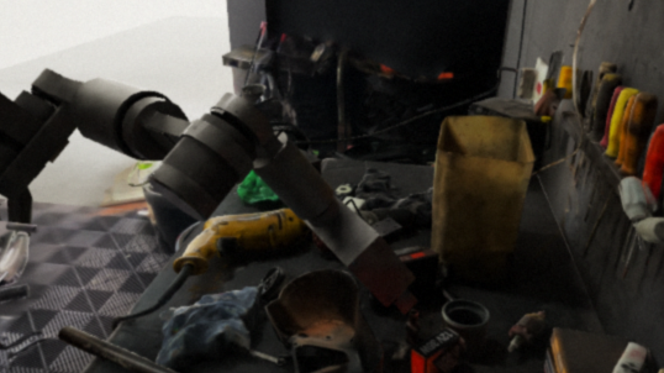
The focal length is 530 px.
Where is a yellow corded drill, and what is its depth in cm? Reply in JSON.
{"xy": [195, 261], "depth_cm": 74.9}
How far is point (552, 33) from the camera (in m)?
1.21
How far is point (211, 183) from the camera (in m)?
0.43
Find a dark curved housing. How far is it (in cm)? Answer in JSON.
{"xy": [310, 299], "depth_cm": 71.7}
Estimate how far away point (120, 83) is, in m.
0.54
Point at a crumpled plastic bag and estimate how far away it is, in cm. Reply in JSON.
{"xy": [207, 339], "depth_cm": 65.6}
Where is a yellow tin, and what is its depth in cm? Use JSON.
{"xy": [485, 162], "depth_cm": 74.0}
